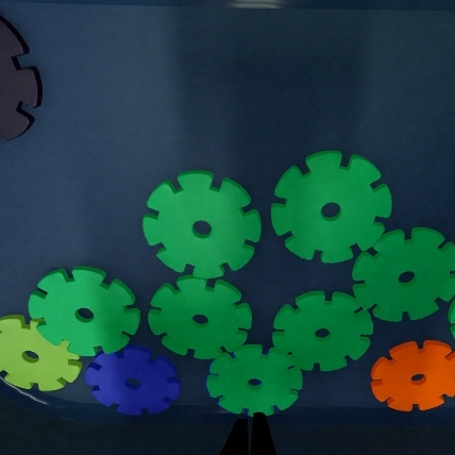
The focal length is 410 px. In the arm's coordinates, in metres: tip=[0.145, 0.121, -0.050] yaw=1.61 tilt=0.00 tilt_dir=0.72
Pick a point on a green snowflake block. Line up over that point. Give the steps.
Green snowflake block: at (177, 254)
Where the gripper would land: (253, 377)
Offset right in the image ~ -0.021 m
Offset up in the image ~ 0.050 m
Image right, in the arm's axes = (cos(yaw), sin(yaw)) = (cos(1.61), sin(1.61)) = (-0.039, 0.999)
Image up, in the arm's axes = (-sin(yaw), cos(yaw)) = (-0.999, -0.039)
Move = offset right * image right + offset up * image up = -0.021 * (-0.039, 0.999) + 0.050 * (-0.999, -0.039) = (-0.049, -0.023) m
New position = tip + move = (0.145, 0.121) + (-0.049, -0.023) = (0.096, 0.098) m
Distance to move = sqrt((-0.049)**2 + (-0.023)**2) = 0.054 m
Lined up before the move (within 0.02 m)? 0.054 >= 0.02, so no
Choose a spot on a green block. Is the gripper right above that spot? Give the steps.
Green block: at (304, 354)
Where the gripper would land: (253, 377)
Offset right in the image ~ 0.017 m
Offset up in the image ~ 0.011 m
Image right, in the arm's axes = (cos(yaw), sin(yaw)) = (cos(1.61), sin(1.61)) = (-0.039, 0.999)
Image up, in the arm's axes = (-sin(yaw), cos(yaw)) = (-0.999, -0.039)
Move = offset right * image right + offset up * image up = 0.017 * (-0.039, 0.999) + 0.011 * (-0.999, -0.039) = (-0.012, 0.017) m
New position = tip + move = (0.145, 0.121) + (-0.012, 0.017) = (0.133, 0.138) m
Distance to move = sqrt((-0.012)**2 + 0.017**2) = 0.021 m
Lined up (within 0.02 m)? 0.021 >= 0.02, so no
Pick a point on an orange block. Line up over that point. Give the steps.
Orange block: at (414, 391)
Where the gripper would land: (253, 377)
Offset right in the image ~ 0.057 m
Offset up in the image ~ -0.007 m
Image right, in the arm's axes = (cos(yaw), sin(yaw)) = (cos(1.61), sin(1.61)) = (-0.039, 0.999)
Image up, in the arm's axes = (-sin(yaw), cos(yaw)) = (-0.999, -0.039)
Move = offset right * image right + offset up * image up = 0.057 * (-0.039, 0.999) + (-0.007) * (-0.999, -0.039) = (0.005, 0.057) m
New position = tip + move = (0.145, 0.121) + (0.005, 0.057) = (0.150, 0.178) m
Distance to move = sqrt(0.005**2 + 0.057**2) = 0.057 m
Lined up before the move (within 0.02 m)? 0.057 >= 0.02, so no
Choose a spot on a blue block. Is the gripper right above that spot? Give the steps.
Blue block: at (162, 369)
Where the gripper would land: (253, 377)
Offset right in the image ~ -0.032 m
Offset up in the image ~ 0.004 m
Image right, in the arm's axes = (cos(yaw), sin(yaw)) = (cos(1.61), sin(1.61)) = (-0.039, 0.999)
Image up, in the arm's axes = (-sin(yaw), cos(yaw)) = (-0.999, -0.039)
Move = offset right * image right + offset up * image up = -0.032 * (-0.039, 0.999) + 0.004 * (-0.999, -0.039) = (-0.003, -0.032) m
New position = tip + move = (0.145, 0.121) + (-0.003, -0.032) = (0.142, 0.089) m
Distance to move = sqrt((-0.003)**2 + (-0.032)**2) = 0.032 m
Lined up (within 0.02 m)? 0.032 >= 0.02, so no
